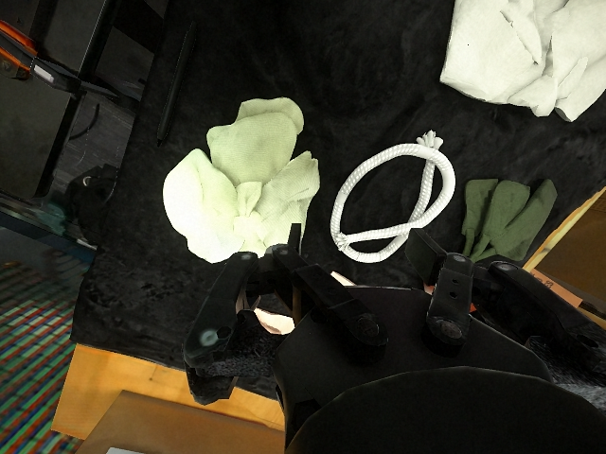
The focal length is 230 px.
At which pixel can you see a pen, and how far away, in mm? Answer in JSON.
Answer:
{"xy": [169, 107], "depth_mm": 274}

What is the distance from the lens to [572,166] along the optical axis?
309 millimetres

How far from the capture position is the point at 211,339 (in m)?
0.074

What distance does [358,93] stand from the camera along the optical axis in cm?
28.3

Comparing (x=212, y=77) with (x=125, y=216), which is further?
(x=125, y=216)

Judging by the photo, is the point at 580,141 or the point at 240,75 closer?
the point at 240,75

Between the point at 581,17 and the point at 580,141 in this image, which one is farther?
the point at 580,141

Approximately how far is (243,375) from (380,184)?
0.288m

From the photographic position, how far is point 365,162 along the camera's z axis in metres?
0.290

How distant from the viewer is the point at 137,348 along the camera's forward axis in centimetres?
38.8

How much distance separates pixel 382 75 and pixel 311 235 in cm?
22.0

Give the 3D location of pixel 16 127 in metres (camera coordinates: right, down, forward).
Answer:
(-0.365, -0.127, 0.295)

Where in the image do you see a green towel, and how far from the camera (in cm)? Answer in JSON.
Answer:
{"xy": [258, 216], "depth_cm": 27.9}

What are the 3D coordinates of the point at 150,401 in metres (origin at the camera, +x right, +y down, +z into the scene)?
(-0.278, 0.318, 0.422)

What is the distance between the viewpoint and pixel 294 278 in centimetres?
9.7

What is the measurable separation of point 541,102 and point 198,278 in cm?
47.8

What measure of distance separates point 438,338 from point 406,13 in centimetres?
34.1

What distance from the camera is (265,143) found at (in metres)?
0.274

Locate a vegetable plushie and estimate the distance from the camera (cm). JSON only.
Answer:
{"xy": [496, 214], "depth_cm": 30.3}

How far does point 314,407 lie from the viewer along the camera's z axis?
2.42 inches
